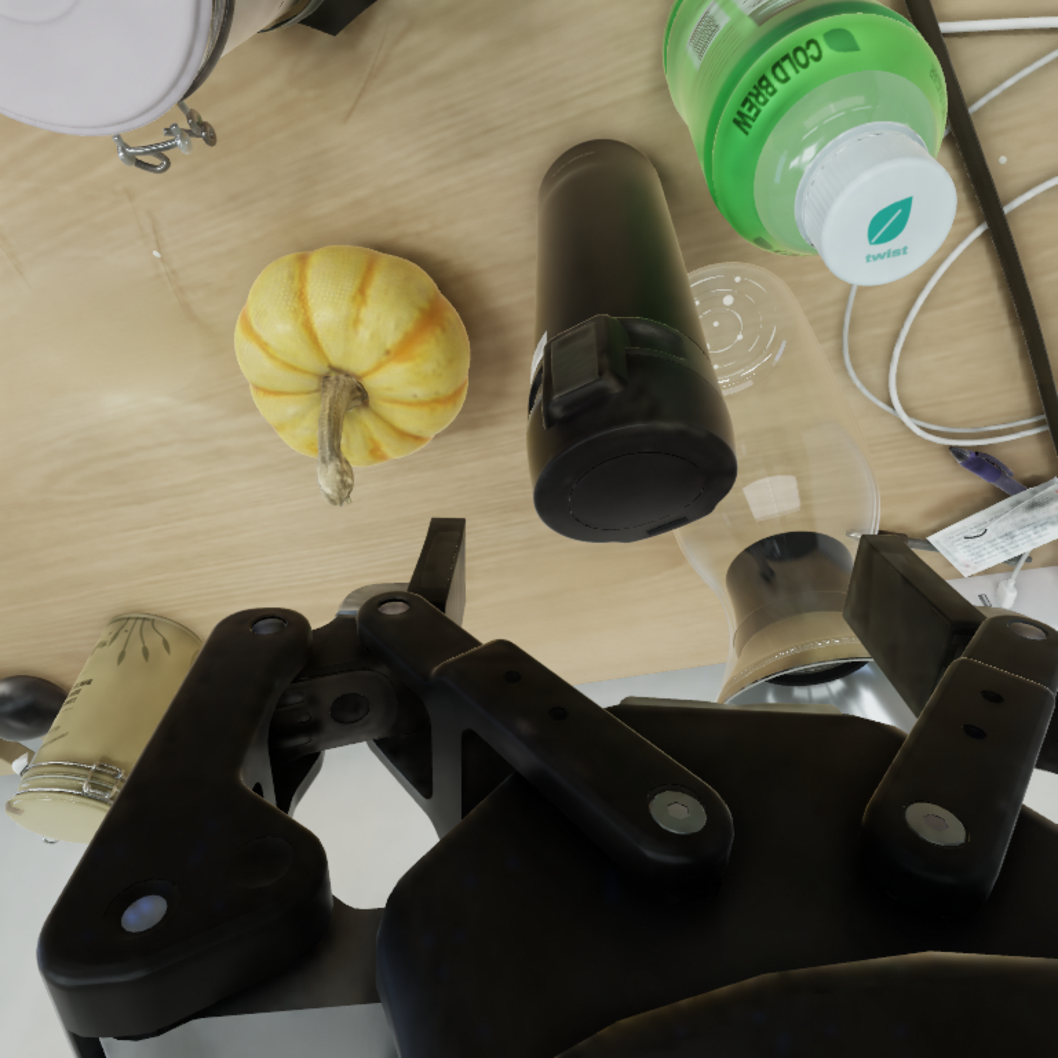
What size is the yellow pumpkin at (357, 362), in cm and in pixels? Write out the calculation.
Actual size ≈ 12.0 cm
Edges: (277, 259), (422, 446)
Size in pixels = √((422 − 277)² + (446 − 259)²) = 237 px
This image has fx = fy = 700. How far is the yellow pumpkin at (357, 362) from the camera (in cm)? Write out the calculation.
Distance from the camera = focal length × actual size / size in pixels = 700 × 12.0 / 237 = 35.4 cm
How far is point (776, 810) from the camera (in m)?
0.079
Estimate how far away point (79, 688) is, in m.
0.575
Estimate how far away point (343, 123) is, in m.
0.340
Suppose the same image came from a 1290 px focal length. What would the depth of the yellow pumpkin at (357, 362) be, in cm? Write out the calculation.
Distance from the camera = focal length × actual size / size in pixels = 1290 × 12.0 / 237 = 65.3 cm
